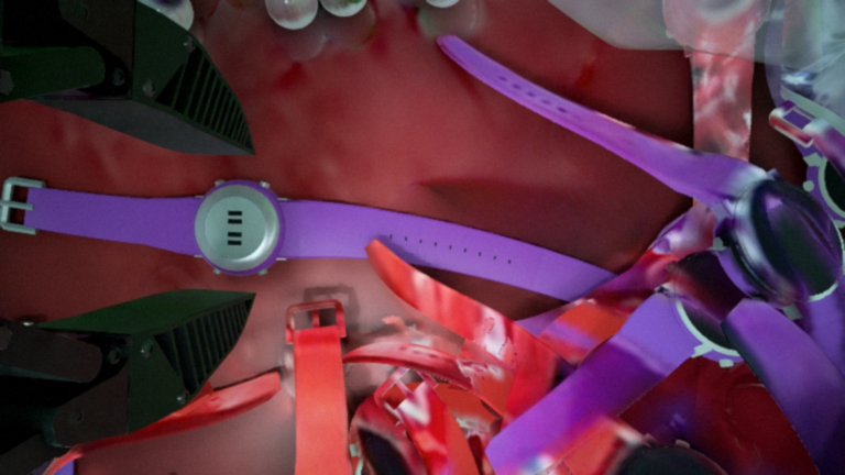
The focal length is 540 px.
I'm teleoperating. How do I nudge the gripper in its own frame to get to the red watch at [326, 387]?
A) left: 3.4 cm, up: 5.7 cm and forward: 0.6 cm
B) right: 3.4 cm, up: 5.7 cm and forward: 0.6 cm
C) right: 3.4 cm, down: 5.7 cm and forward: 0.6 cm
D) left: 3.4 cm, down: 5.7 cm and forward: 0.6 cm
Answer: C
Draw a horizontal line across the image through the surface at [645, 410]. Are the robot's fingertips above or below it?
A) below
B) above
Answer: B
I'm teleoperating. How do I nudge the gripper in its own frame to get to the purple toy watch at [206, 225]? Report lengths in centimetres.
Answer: left: 1.3 cm, down: 0.1 cm and forward: 1.2 cm
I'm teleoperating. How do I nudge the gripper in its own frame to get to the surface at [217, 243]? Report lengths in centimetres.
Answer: left: 0.9 cm, down: 0.7 cm and forward: 1.3 cm
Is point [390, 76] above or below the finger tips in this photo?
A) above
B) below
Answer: A
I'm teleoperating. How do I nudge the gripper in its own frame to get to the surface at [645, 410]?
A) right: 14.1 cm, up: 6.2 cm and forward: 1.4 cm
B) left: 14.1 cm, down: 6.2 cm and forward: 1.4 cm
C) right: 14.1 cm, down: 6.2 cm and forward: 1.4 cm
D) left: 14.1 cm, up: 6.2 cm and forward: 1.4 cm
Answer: C
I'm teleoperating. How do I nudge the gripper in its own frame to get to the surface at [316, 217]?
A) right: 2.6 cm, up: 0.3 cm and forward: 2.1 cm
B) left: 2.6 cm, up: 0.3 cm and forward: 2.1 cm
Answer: A
